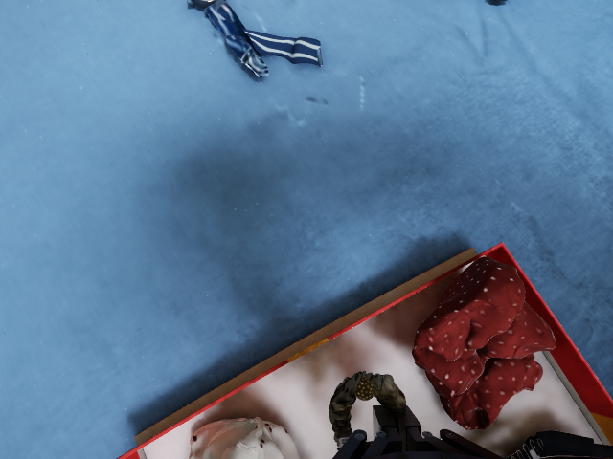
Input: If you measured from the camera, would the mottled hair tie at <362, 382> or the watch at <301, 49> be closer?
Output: mottled hair tie
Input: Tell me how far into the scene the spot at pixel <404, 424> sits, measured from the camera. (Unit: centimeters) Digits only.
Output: 15.3
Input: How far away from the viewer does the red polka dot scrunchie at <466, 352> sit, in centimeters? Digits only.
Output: 18.0
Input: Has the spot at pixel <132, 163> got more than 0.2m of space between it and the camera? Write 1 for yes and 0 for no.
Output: 1
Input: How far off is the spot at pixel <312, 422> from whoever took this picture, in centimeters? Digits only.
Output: 21.6
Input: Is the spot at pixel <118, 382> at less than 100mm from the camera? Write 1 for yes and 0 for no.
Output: 0
